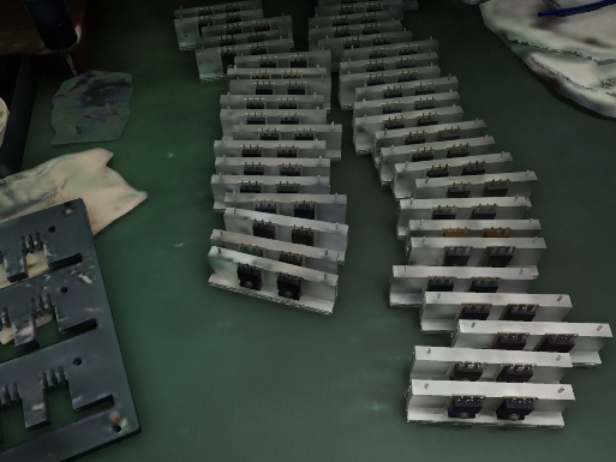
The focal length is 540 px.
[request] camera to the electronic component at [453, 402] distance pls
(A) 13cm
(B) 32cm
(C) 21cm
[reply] (B) 32cm
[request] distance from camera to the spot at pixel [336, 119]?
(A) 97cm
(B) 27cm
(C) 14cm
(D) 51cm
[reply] (D) 51cm
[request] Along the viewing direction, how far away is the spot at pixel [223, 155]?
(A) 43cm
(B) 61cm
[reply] (A) 43cm
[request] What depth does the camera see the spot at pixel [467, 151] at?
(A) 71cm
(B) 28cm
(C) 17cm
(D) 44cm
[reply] (D) 44cm
